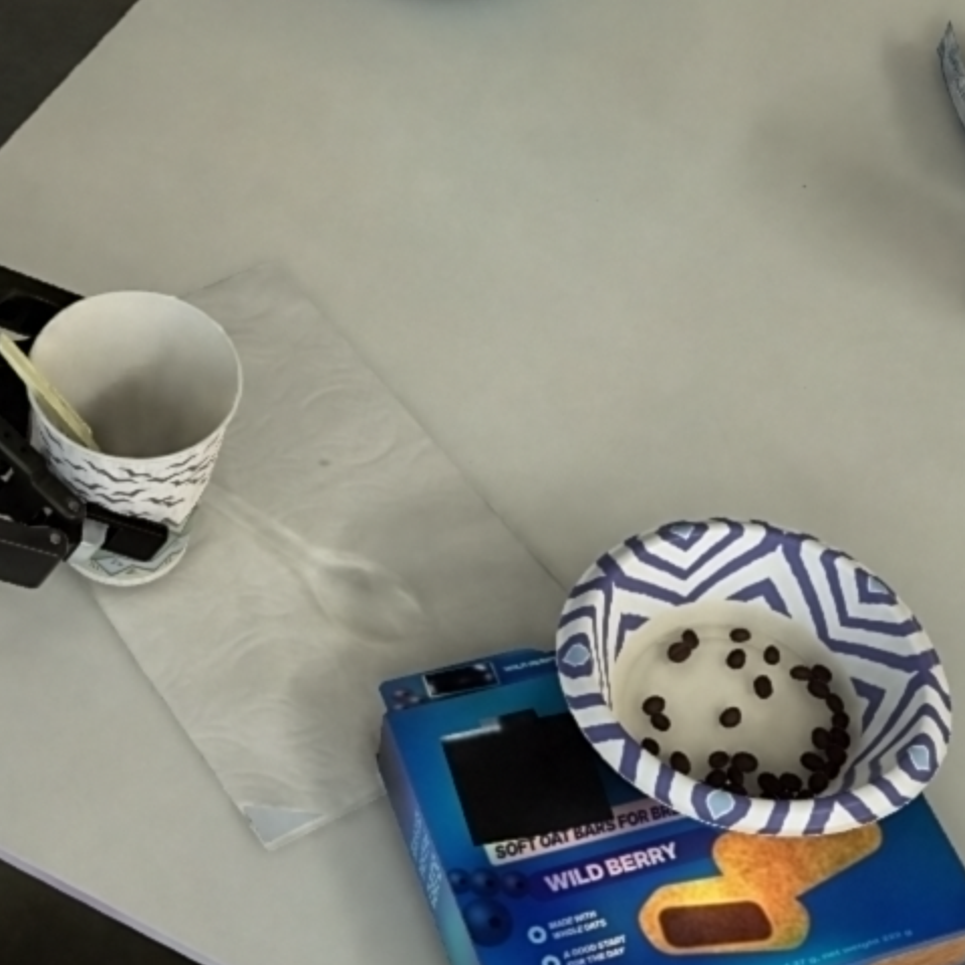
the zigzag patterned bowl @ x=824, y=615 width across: 15 cm
